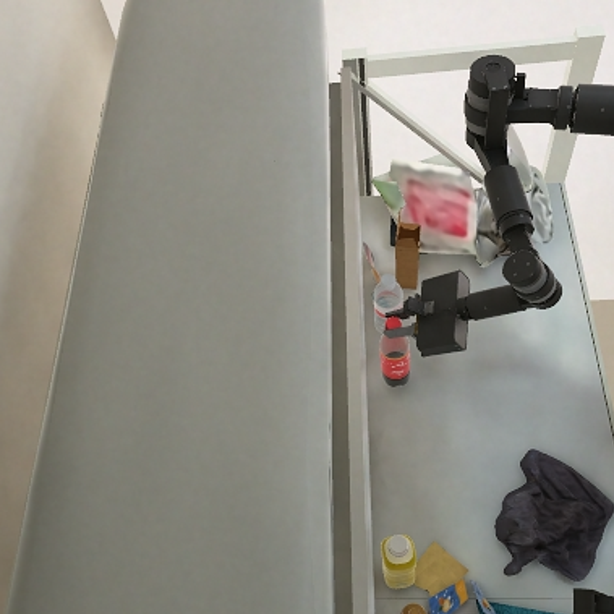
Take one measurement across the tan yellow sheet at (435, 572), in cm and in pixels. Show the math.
True size ~ 8.0 cm
Endpoints: (423, 588), (451, 555)
Size in the image = sqrt((451 - 423)**2 + (588 - 555)**2) = 43 px
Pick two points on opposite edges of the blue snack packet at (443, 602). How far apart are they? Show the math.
True size ~ 8.1 cm
Endpoints: (431, 613), (464, 583)
Size in the image = sqrt((464 - 431)**2 + (613 - 583)**2) = 45 px
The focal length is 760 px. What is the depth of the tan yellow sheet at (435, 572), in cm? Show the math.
Depth = focal length * true size / size in the image = 760 * 8.0 / 43 = 141.4 cm
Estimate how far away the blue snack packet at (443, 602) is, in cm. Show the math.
Depth = focal length * true size / size in the image = 760 * 8.1 / 45 = 136.8 cm
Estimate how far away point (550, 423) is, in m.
1.50
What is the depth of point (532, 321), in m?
1.62
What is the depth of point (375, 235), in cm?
179.2
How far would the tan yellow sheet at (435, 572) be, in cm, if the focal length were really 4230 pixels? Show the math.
Depth = focal length * true size / size in the image = 4230 * 8.0 / 43 = 787.0 cm
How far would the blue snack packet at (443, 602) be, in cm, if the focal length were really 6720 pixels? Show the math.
Depth = focal length * true size / size in the image = 6720 * 8.1 / 45 = 1209.6 cm
